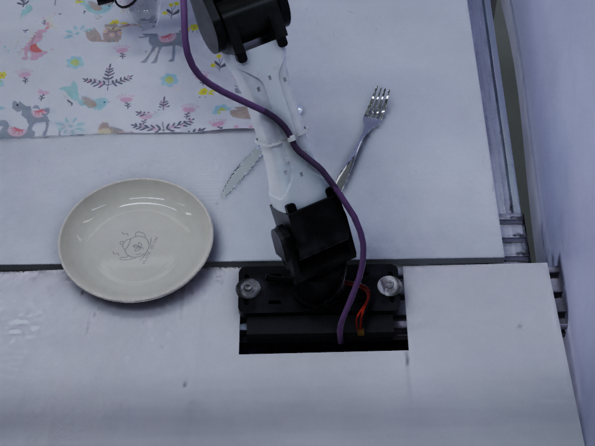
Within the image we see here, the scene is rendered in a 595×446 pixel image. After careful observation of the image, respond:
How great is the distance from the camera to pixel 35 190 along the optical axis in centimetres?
164.5

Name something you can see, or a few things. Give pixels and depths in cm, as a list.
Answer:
- beige plate (104, 229): 159.8 cm
- silver fork (368, 124): 170.3 cm
- silver table knife (242, 172): 165.4 cm

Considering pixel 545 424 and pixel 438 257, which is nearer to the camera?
pixel 545 424

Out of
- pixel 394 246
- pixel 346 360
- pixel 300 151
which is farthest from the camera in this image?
pixel 394 246

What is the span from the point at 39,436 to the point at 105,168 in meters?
0.407

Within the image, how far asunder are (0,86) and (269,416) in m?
0.665

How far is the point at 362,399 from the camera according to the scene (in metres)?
1.444

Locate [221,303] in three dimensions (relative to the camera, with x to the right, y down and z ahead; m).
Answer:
(-0.095, 0.101, 1.529)

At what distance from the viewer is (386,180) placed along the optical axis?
1648 millimetres

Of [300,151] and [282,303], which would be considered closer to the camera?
[300,151]

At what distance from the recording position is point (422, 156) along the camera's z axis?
167.2cm

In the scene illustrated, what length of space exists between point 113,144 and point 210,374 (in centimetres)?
39.7

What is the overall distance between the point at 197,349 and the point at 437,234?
350 mm

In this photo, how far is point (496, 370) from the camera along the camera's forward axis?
1466 millimetres

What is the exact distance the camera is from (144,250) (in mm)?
1574

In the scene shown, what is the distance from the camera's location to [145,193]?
162.5 cm

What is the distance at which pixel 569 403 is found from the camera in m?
1.437

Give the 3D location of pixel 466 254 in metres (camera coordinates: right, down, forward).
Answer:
(0.217, 0.041, 1.572)
